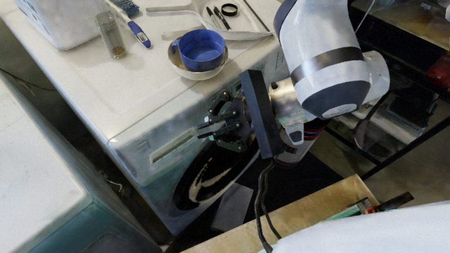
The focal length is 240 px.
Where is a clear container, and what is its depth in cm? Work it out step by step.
Location: (115, 42)
Edges: (103, 39), (121, 31)
Size in pixels = √((121 - 103)² + (39 - 31)²) = 20 px
True size ≈ 4.5 cm
Depth = focal length · true size / size in pixels = 240 · 4.5 / 20 = 54.0 cm
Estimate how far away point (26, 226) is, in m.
0.458
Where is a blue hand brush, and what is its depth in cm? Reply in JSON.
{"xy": [135, 29], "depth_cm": 64.0}
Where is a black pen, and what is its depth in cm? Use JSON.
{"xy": [216, 11], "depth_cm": 73.2}
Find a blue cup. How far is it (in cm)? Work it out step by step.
Location: (210, 53)
Edges: (180, 55), (225, 44)
Size in pixels = √((225 - 180)² + (55 - 44)²) = 46 px
True size ≈ 10.8 cm
Depth = focal length · true size / size in pixels = 240 · 10.8 / 46 = 56.3 cm
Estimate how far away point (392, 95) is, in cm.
134.9
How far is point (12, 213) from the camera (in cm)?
47.0
